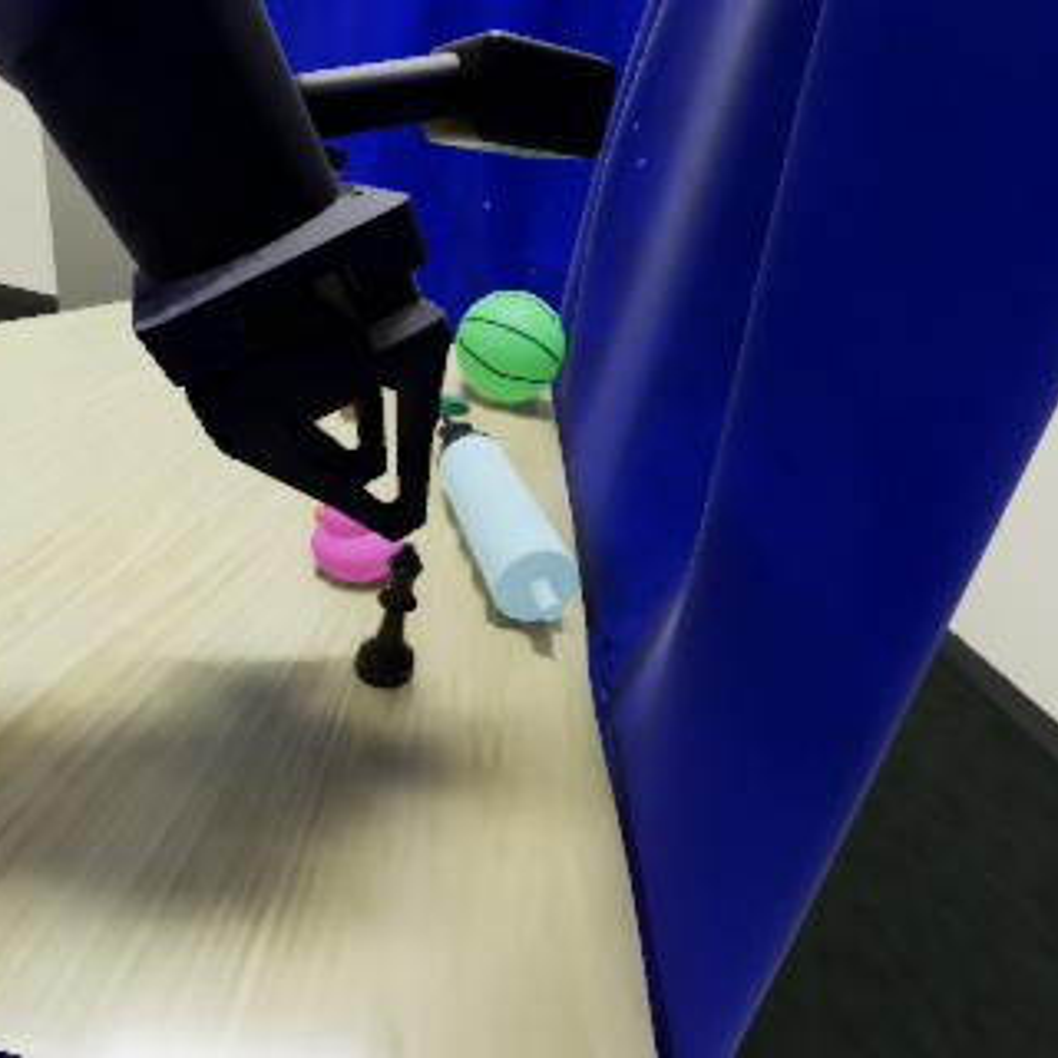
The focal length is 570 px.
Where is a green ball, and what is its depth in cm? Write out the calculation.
Position in the image: (517, 332)
Endpoints: (510, 290), (510, 402)
Apparent size = 402 - 290 = 112 px
Real size: about 12.8 cm
Distance from the camera = focal length * real size / apparent size = 570 * 12.8 / 112 = 65.1 cm
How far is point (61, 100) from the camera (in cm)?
11.3
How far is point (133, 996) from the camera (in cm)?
14.2
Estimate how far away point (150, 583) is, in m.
0.279
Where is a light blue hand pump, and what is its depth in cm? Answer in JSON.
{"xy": [540, 560], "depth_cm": 29.8}
